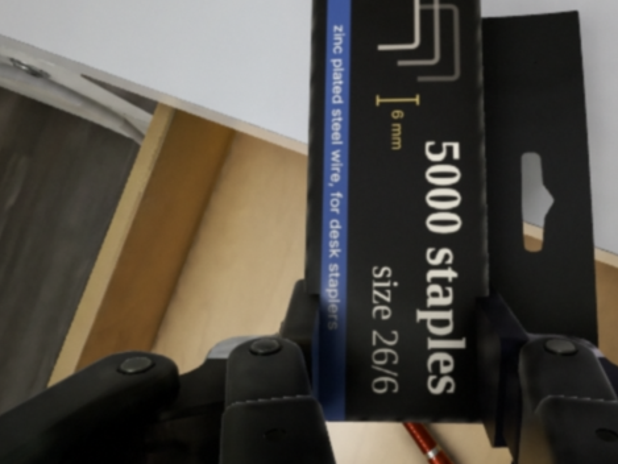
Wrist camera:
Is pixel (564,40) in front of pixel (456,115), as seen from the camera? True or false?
false
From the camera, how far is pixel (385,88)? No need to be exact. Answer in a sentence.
From where the picture was taken, pixel (385,88) is about 13 cm away.
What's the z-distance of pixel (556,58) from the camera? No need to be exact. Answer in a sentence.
The distance from the camera to pixel (556,58) is 15 cm.
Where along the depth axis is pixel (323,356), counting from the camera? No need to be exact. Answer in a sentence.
In camera coordinates, pixel (323,356) has a depth of 12 cm.
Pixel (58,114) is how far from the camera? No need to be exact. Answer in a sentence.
The depth of pixel (58,114) is 129 cm.
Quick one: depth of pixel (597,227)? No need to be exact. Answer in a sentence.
Pixel (597,227) appears at a camera distance of 20 cm.
